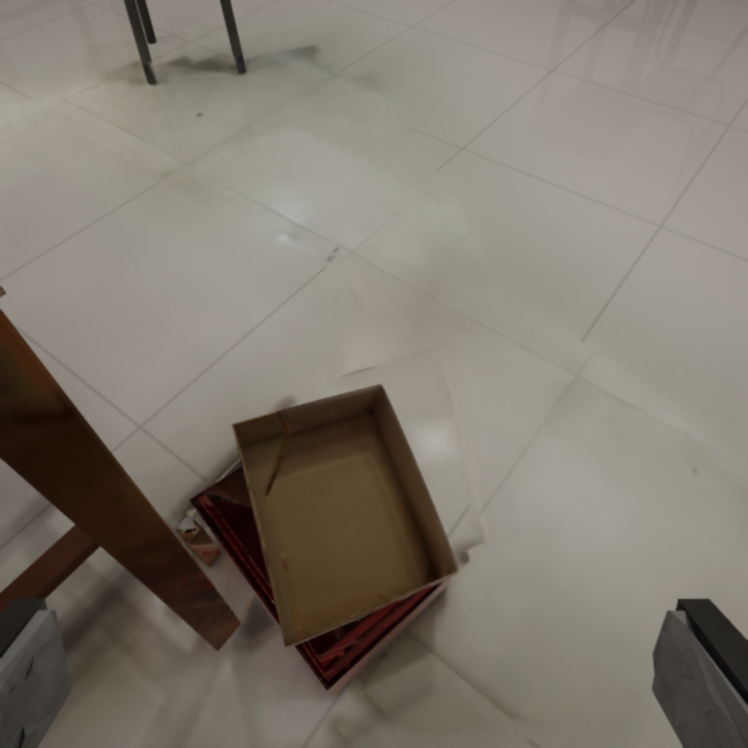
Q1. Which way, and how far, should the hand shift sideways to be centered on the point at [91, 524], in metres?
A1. left by 0.227

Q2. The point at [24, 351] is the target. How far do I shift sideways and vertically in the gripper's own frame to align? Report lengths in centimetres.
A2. left by 19.9 and down by 2.5

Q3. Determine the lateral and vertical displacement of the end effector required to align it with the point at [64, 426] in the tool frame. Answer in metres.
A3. left by 0.206 and down by 0.087

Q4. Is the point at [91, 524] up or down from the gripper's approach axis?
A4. down

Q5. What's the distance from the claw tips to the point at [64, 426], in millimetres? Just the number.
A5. 353

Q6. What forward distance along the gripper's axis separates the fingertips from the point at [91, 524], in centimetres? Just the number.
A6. 31.7

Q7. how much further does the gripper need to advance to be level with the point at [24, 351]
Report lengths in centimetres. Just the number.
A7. 23.9

